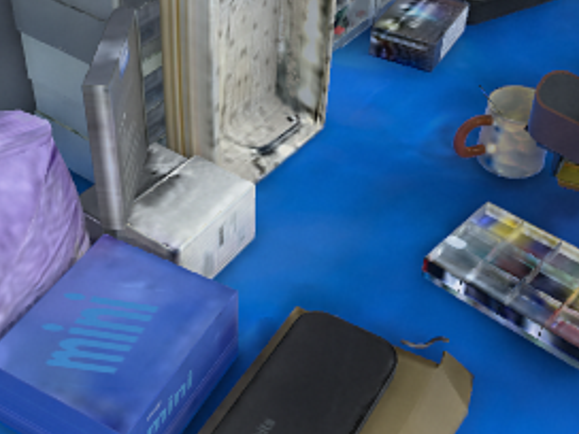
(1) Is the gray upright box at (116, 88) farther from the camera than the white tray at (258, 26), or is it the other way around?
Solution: The white tray lies farther out.
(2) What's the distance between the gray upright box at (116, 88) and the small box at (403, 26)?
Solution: roughly 623 millimeters
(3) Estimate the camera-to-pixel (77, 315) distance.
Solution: Close to 867 millimeters.
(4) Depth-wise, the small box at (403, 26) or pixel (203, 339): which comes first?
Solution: Pixel (203, 339) is closest.
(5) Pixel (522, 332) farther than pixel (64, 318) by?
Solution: Around 142 millimeters deeper.
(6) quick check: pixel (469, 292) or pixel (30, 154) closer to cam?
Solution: The closer one is pixel (30, 154).
